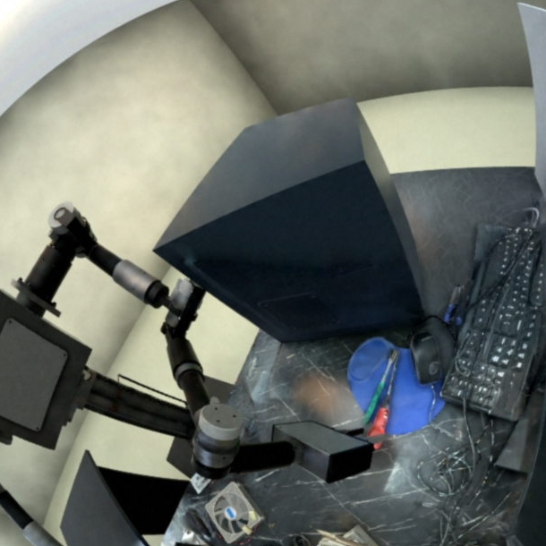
Seen from the camera, the red handled screwdriver at 381,422 lies at a depth of forty-four centimetres.
Measured from the camera, the black mouse at 422,344 is forty-eight centimetres away.
In the real scene, the black mouse at 422,344 and the black keyboard at 509,346 are separated by nineteen centimetres, point to point.
The scene depth at point 230,447 is twenty-seven centimetres.
Of the pair point 379,327 and the black keyboard at 509,346, the one farther out is point 379,327.
The estimated distance from the dark desktop computer case at 322,217 to point 363,381 is thirty-eight centimetres.
Between the grey computer fan at 233,510 and the dark desktop computer case at 322,217, the lens is nearest to the dark desktop computer case.
From the lens, point 497,287 is about forty-five centimetres away.
